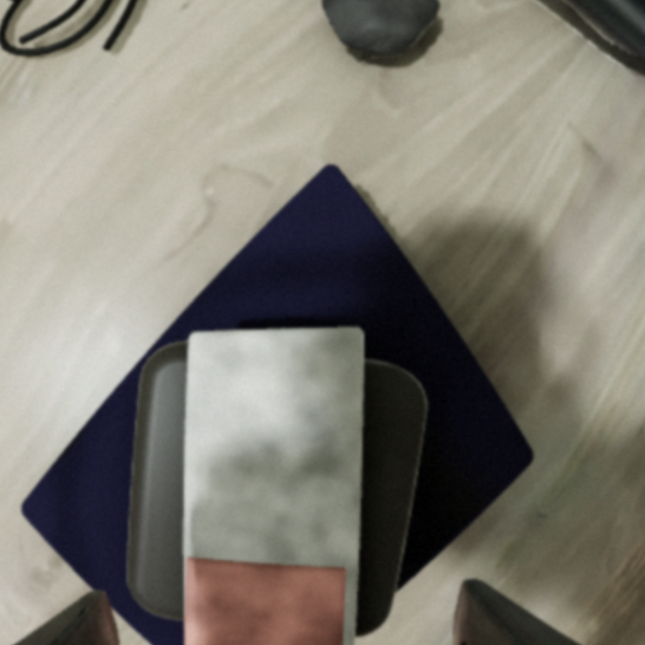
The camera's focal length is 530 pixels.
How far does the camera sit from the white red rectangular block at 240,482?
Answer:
~13.1 cm.
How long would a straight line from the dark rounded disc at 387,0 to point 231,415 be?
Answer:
~17.9 cm.
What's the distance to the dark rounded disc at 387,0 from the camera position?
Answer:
~19.5 cm.
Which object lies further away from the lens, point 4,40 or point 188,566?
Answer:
Point 4,40.
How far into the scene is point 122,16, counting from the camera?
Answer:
~20.2 cm.
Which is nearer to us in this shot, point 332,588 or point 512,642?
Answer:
Point 512,642.
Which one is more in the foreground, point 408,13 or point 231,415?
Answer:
Point 231,415.
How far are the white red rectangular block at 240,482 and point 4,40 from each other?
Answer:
~22.9 cm.
